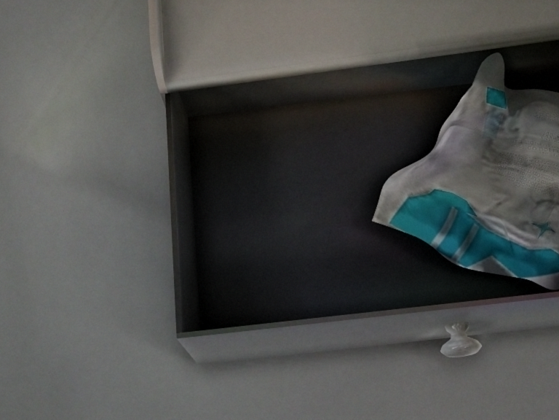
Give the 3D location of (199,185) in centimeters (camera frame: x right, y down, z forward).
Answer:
(-4.2, -1.3, 42.1)

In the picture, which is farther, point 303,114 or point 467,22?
point 303,114

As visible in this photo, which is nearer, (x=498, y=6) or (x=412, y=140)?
(x=498, y=6)

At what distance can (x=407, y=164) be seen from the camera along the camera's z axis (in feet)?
1.368

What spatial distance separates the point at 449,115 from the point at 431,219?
7.2 centimetres

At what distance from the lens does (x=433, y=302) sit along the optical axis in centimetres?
38.9

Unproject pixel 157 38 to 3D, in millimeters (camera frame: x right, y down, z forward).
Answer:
(-56, -79, 371)

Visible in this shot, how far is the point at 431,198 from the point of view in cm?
38.5

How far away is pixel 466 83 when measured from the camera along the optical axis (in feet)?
1.416

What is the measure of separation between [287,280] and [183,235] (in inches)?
2.36

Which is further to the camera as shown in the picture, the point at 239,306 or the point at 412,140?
the point at 412,140

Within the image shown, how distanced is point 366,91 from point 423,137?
0.039m

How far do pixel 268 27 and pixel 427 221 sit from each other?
12.0 centimetres

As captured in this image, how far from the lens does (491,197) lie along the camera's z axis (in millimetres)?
380

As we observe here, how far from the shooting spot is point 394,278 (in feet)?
1.295

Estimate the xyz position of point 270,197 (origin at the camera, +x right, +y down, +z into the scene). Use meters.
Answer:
(-0.005, -0.006, 0.415)

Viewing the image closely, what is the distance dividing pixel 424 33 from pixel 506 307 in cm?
13.2

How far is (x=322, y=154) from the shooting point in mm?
422

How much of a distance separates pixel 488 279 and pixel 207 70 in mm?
168

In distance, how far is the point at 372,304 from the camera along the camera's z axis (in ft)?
1.282

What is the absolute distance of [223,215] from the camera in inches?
16.27
